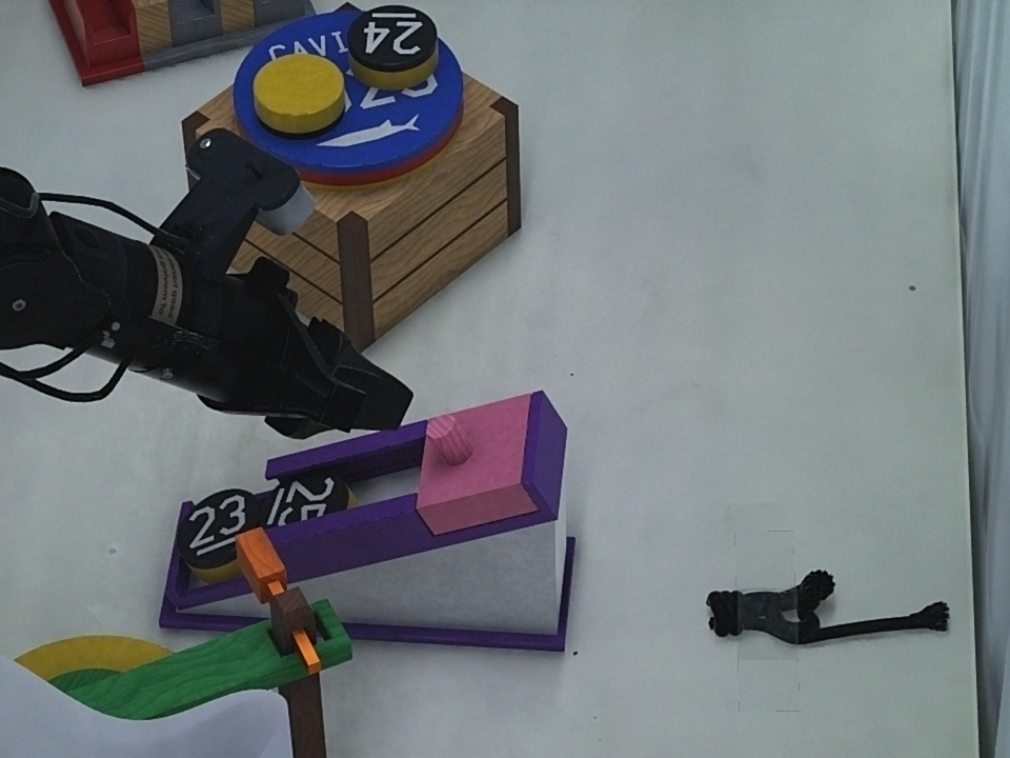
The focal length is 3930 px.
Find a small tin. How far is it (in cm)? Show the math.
Pixel: (305, 111)
Endpoints: (253, 96), (344, 96)
Size in pixels = 344 − 253 = 91 px
Actual size ≈ 5.0 cm
Distance = focal length × actual size ÷ size in pixels = 3930 × 5.0 ÷ 91 = 215.9 cm
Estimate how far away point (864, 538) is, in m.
2.087
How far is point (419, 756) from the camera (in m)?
2.002
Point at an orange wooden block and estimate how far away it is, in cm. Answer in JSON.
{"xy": [253, 559], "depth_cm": 183.7}
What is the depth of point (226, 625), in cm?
206.1
